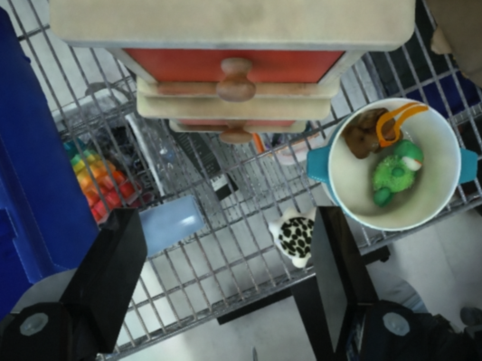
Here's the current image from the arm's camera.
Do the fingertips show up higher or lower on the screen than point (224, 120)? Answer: lower
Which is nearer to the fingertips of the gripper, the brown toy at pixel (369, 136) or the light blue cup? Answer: light blue cup
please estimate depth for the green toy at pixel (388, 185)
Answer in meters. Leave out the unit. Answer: 0.327
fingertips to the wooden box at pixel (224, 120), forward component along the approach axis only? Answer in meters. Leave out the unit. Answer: 0.200
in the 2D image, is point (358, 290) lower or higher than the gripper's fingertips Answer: lower
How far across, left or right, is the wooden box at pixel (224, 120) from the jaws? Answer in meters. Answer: 0.014 to the left
